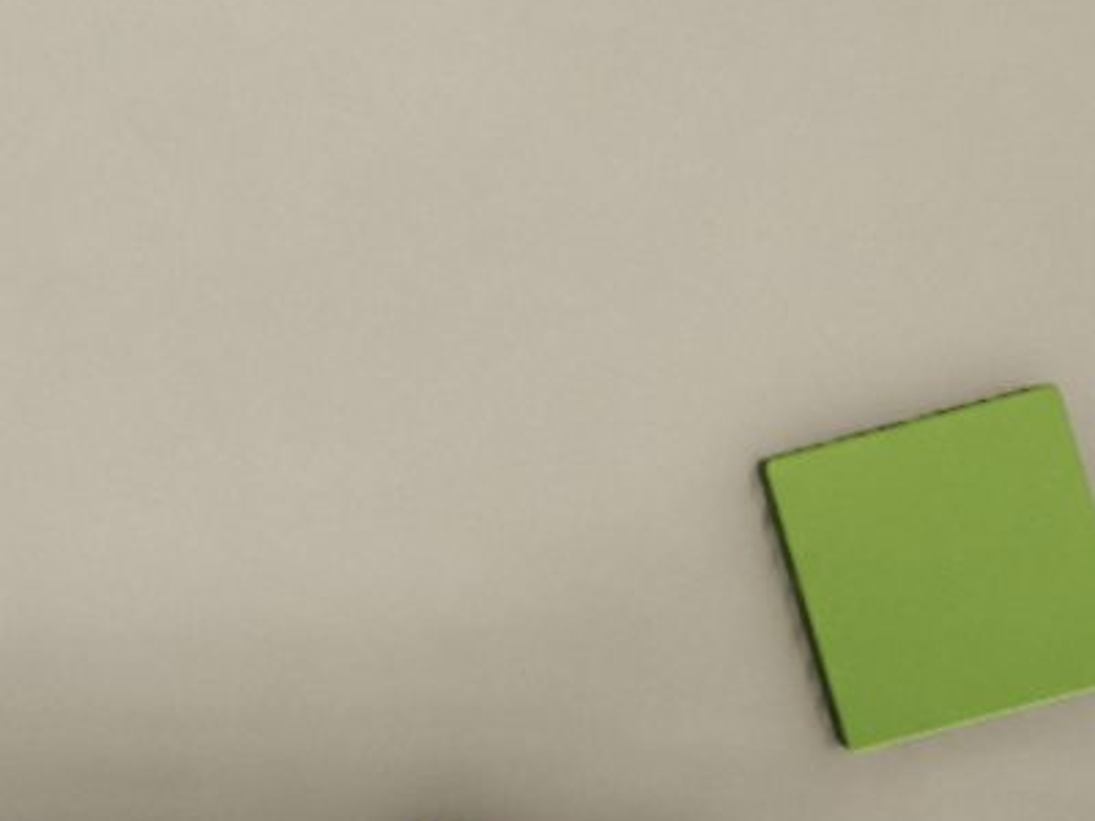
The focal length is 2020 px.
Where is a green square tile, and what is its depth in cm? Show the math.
Pixel: (967, 545)
Edges: (907, 419), (992, 716)
Span in the image = √((992 - 907)² + (716 - 419)²) = 309 px
Real span ≈ 2.6 cm
Depth = focal length · real span / span in the image = 2020 · 2.6 / 309 = 17.0 cm
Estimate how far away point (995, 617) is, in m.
0.170
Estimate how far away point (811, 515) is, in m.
0.171
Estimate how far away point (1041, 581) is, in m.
0.171
